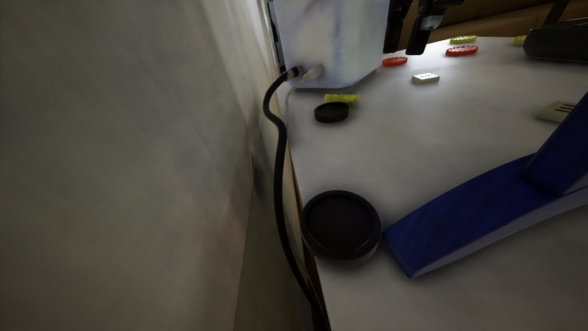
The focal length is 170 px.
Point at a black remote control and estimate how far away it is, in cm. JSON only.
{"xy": [566, 38], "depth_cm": 15.2}
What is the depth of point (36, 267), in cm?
3.2
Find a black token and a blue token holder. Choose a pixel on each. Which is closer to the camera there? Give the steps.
Black token: at (337, 223), depth ≈ 7.1 cm
Blue token holder: at (536, 175), depth ≈ 5.0 cm
Depths: 5.0 < 7.1
Answer: blue token holder
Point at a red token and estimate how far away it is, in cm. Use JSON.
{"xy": [456, 52], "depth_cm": 22.7}
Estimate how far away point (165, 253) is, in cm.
6.1
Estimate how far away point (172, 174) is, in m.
0.071
